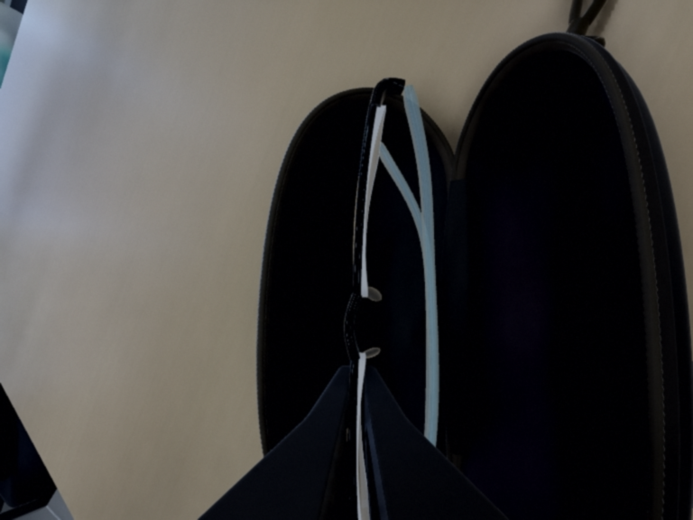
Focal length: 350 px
Need depth of the folded glasses at (376,150) from the camera. Measure in mm. Answer in JSON.
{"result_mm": 120}

What's the depth to the surface at (269,28), in mm? Answer in JSON.
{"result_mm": 218}

I'd like to know the distance between the surface at (78,189) and the folded glasses at (376,150). Measure in mm. Answer in JSON.
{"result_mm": 314}

Along the viewing direction, how far away is the surface at (243,301), in mm? Answer in JSON.
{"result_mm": 203}

